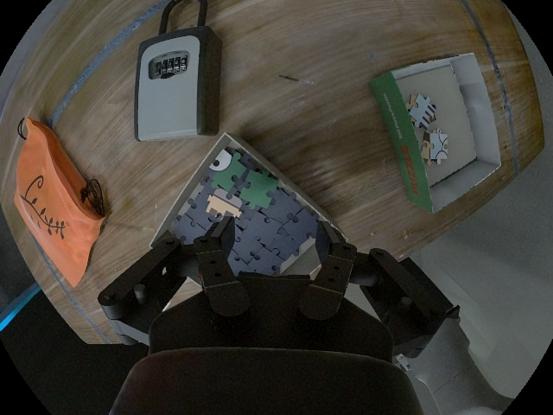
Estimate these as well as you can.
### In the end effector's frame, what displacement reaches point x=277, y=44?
In the end effector's own frame, reaching point x=277, y=44 takes a move of 0.1 centimetres right, 17.6 centimetres up and 8.8 centimetres forward.

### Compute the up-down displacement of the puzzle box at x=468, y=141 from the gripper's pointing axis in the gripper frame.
9.1 centimetres up in the wrist view.

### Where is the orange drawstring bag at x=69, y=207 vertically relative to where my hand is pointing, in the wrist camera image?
Just 0.4 centimetres up.

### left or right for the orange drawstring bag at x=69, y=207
Left, as far as I can tell.

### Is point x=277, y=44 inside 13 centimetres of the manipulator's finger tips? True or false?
False

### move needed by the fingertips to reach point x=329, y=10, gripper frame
Estimate: 6.1 centimetres right, 23.1 centimetres up and 8.9 centimetres forward.

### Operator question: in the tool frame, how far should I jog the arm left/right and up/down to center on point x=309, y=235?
In the gripper's frame, pointing the fingers straight at point x=309, y=235 calls for a shift of 3.8 centimetres right and 4.1 centimetres down.

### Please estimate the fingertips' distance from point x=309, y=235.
About 9.5 centimetres from point x=309, y=235.

